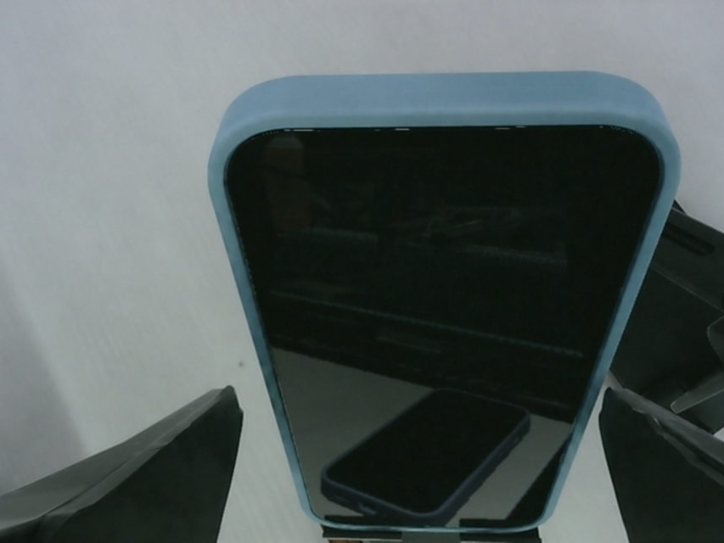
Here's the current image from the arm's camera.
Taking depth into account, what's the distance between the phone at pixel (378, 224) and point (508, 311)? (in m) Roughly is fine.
The straight-line distance between the phone at pixel (378, 224) and point (508, 311) is 0.03m.
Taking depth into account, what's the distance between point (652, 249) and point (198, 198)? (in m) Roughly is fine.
The straight-line distance between point (652, 249) and point (198, 198) is 0.23m.
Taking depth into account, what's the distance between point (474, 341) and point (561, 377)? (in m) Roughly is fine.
The straight-line distance between point (474, 341) and point (561, 377) is 0.02m.
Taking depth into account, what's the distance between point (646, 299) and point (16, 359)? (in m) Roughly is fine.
The straight-line distance between point (646, 299) and point (16, 359) is 0.28m.
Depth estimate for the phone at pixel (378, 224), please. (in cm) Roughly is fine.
In camera coordinates, the phone at pixel (378, 224) has a depth of 11cm.
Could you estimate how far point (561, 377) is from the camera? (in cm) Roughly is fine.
Point (561, 377) has a depth from the camera of 14cm.
